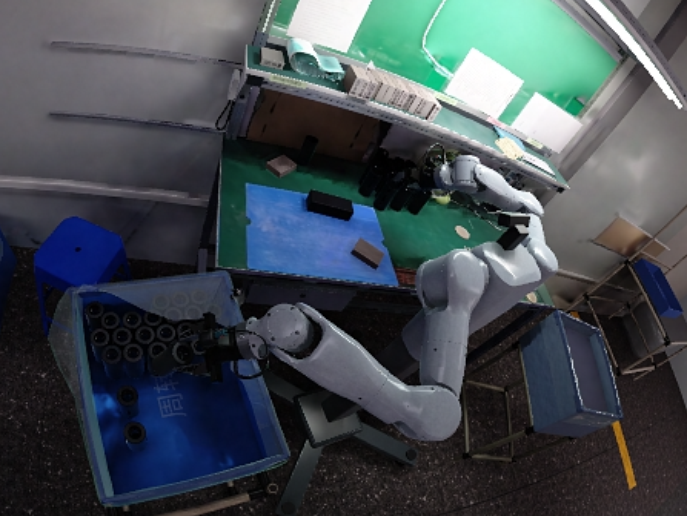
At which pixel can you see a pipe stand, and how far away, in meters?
[265,487], 0.943 meters

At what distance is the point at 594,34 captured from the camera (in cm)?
118.2

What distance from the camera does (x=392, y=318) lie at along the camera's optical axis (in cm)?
238.9

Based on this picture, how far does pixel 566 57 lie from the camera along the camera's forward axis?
1273mm

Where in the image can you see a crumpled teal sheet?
(321, 66)

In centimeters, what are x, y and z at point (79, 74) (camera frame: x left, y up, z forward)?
(91.4, 68.4, 104.5)

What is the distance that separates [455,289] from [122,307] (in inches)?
32.90

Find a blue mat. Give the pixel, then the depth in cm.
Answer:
[306, 241], 118.8 cm

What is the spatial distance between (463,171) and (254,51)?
2.384 feet

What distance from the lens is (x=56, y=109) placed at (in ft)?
3.651

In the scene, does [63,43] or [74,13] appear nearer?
[74,13]

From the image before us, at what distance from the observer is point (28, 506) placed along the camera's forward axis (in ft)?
3.031

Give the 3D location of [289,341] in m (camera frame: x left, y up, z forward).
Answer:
(0.091, -0.143, 0.643)

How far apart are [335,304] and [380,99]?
26.83 inches

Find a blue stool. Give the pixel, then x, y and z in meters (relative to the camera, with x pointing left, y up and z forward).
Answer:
(69, 255), at (1.004, 0.026, 1.178)

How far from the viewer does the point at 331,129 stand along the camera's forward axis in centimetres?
147.1

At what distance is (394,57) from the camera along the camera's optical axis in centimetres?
122.8

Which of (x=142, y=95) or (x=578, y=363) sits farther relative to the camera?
(x=578, y=363)

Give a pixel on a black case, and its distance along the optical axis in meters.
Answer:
[326,206], 1.269 meters

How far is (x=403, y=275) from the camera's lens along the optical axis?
1.285 metres

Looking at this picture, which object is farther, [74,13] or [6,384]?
[6,384]

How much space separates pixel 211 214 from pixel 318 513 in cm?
144.8
